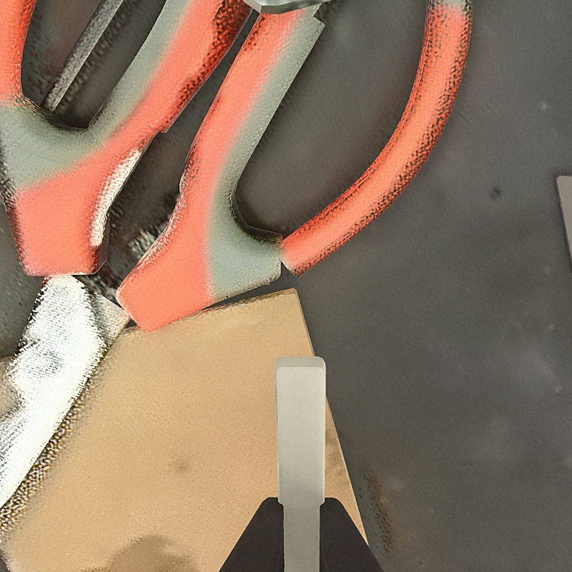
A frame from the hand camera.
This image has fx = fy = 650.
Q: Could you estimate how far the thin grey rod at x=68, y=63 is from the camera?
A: roughly 13 centimetres
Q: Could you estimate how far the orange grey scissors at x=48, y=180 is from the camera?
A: roughly 13 centimetres
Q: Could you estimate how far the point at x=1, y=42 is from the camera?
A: roughly 12 centimetres
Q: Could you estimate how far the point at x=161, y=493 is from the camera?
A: roughly 17 centimetres
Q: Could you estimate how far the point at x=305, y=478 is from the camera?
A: roughly 10 centimetres
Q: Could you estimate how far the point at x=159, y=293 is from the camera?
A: roughly 14 centimetres
